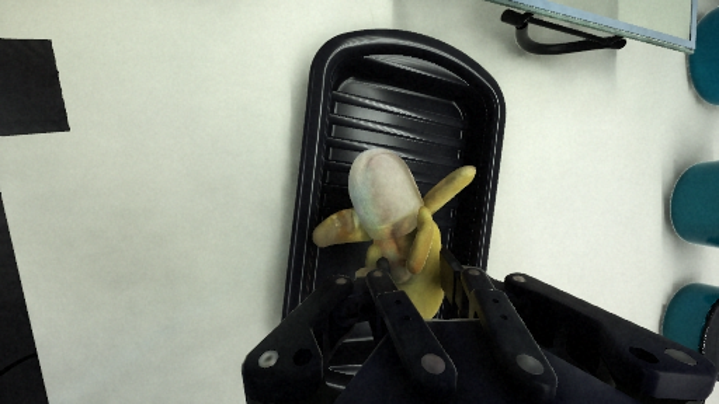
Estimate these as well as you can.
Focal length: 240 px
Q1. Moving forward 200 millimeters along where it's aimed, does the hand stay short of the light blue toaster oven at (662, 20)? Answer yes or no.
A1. no

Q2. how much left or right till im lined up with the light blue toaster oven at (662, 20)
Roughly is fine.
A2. right: 22 centimeters

